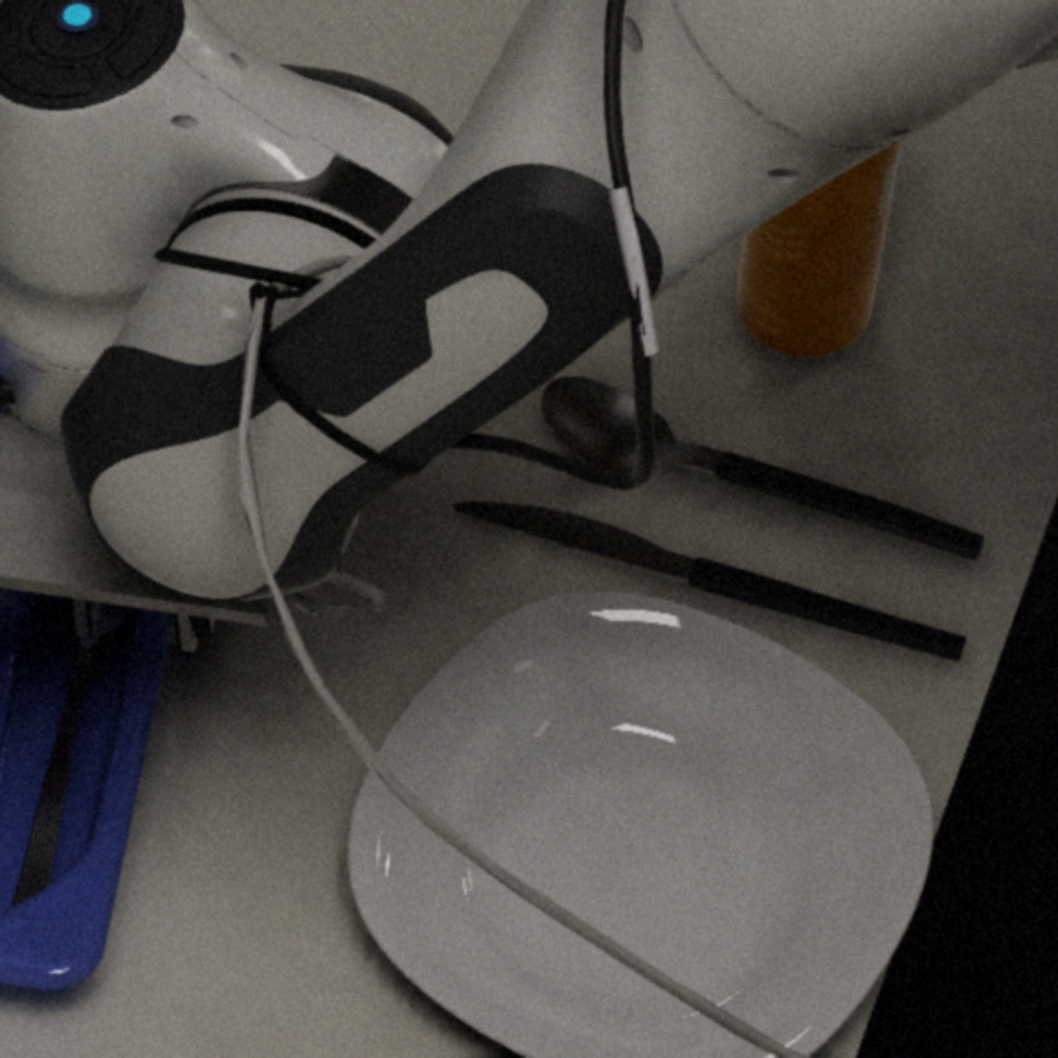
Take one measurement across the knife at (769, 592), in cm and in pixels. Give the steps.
Actual span ≈ 20.8 cm
Endpoints: (479, 501), (962, 654)
Apparent span = sqrt((962 - 479)^2 + (654 - 501)^2) = 507 px
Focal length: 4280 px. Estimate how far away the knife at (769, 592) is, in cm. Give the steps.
Distance = focal length * actual span / apparent span = 4280 * 20.8 / 507 = 175.6 cm
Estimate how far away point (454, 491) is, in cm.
179.1
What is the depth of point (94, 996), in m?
1.67
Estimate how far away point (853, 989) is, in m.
1.61
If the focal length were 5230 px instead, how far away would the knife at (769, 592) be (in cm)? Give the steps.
Distance = focal length * actual span / apparent span = 5230 * 20.8 / 507 = 214.6 cm
